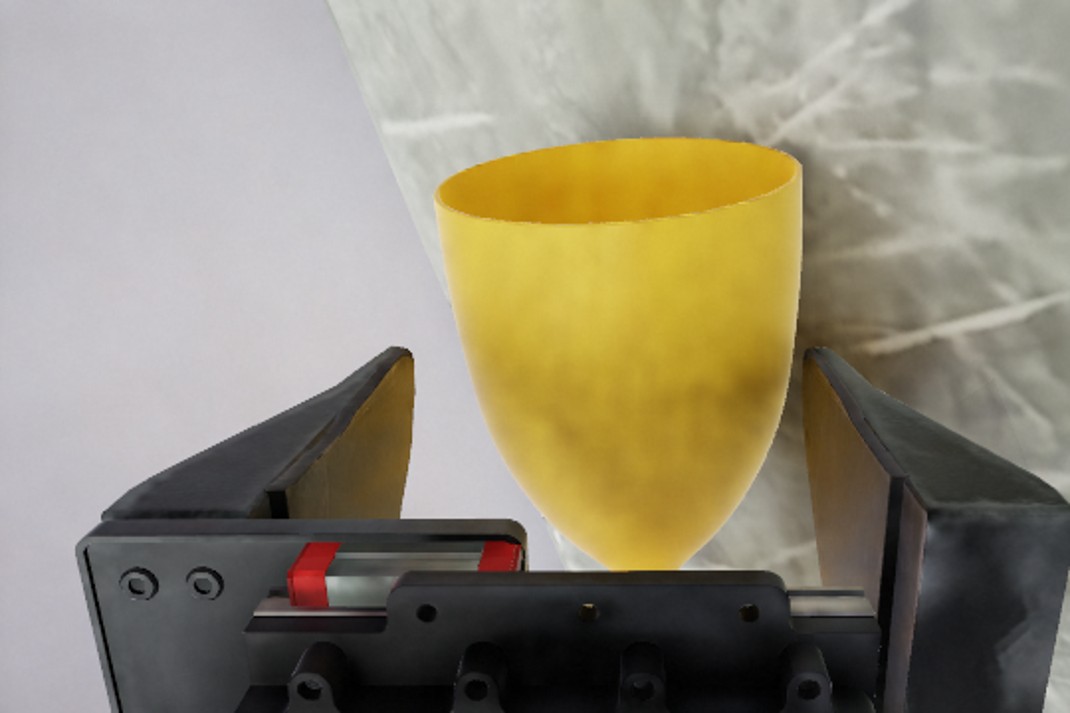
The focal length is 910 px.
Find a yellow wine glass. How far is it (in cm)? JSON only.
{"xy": [573, 333], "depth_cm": 17.7}
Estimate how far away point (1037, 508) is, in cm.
12.9
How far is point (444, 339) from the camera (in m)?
0.340
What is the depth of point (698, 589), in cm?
11.1
